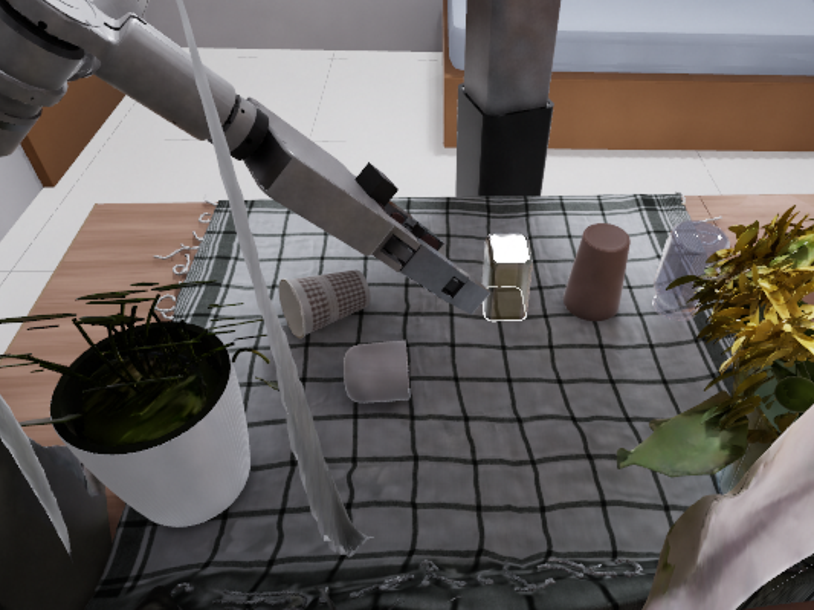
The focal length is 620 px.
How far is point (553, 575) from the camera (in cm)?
53.7
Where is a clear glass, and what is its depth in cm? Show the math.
Location: (507, 249)
Edge pixels: (507, 233), (507, 321)
Size in pixels = 321 - 233 = 88 px
Real size ≈ 11.1 cm
Depth = focal length · real size / size in pixels = 620 · 11.1 / 88 = 78.2 cm
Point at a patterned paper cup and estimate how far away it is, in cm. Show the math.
Location: (306, 295)
Edge pixels: (283, 313), (362, 273)
Size in pixels = √((362 - 283)² + (313 - 273)²) = 89 px
Real size ≈ 11.2 cm
Depth = focal length · real size / size in pixels = 620 · 11.2 / 89 = 78.0 cm
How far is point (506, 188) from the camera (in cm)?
120.5
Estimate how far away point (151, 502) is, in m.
0.528
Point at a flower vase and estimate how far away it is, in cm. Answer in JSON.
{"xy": [715, 438], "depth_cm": 46.6}
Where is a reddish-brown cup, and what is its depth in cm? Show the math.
Location: (587, 277)
Edge pixels: (588, 320), (604, 223)
Size in pixels = √((604 - 588)² + (320 - 223)²) = 98 px
Real size ≈ 12.6 cm
Depth = focal length · real size / size in pixels = 620 · 12.6 / 98 = 79.7 cm
